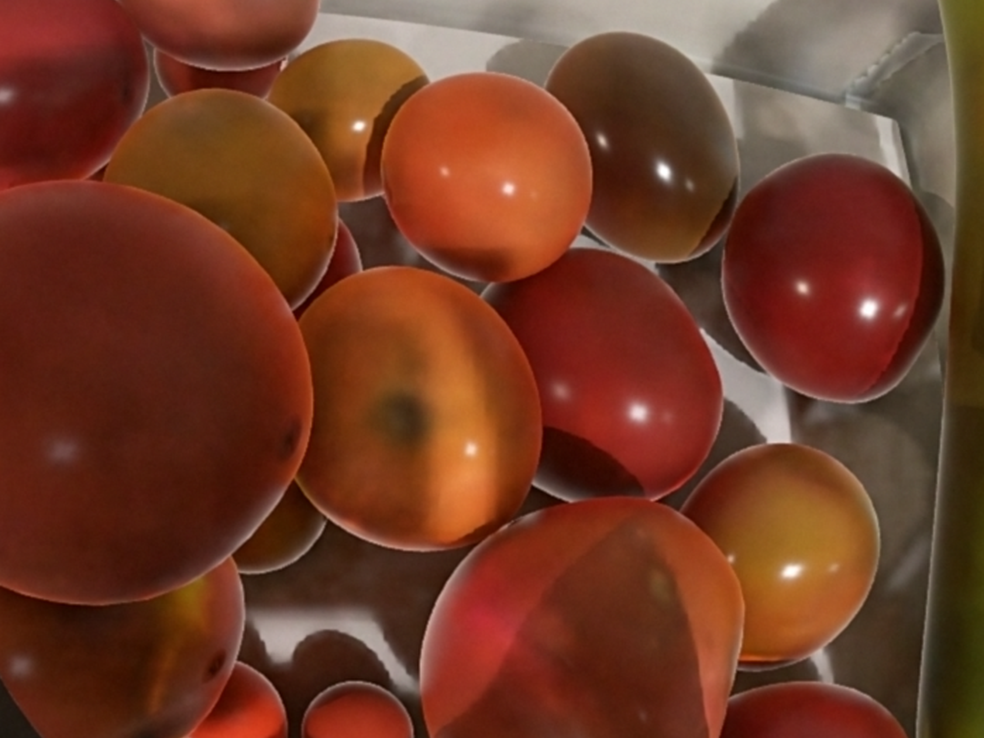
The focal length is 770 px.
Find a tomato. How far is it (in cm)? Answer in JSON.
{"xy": [527, 195], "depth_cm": 18.0}
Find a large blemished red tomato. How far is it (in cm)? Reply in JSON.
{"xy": [575, 693], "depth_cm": 12.2}
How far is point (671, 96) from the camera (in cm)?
24.6
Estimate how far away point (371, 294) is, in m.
0.162
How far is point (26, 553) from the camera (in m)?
0.091
